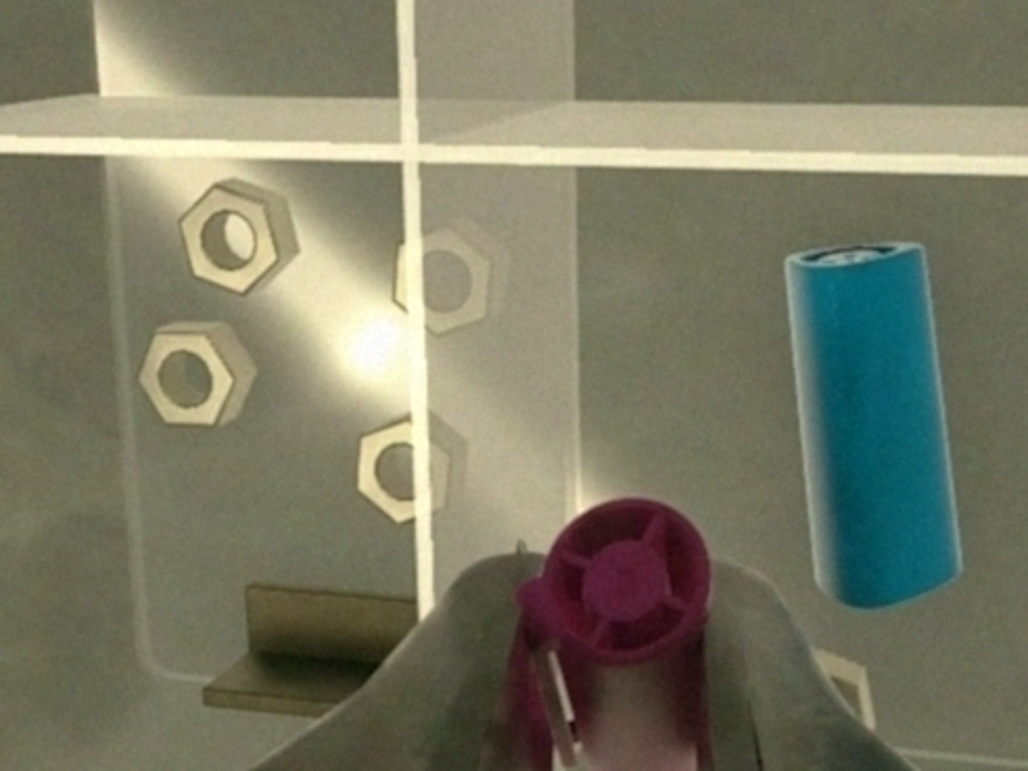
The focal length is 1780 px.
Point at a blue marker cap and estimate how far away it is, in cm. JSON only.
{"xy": [849, 460], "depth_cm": 15.1}
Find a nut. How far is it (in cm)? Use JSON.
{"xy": [270, 224], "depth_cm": 16.8}
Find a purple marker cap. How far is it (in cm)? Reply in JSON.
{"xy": [604, 621], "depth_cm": 12.1}
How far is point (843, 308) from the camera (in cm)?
14.9
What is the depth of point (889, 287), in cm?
15.0
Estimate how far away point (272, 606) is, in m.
0.180
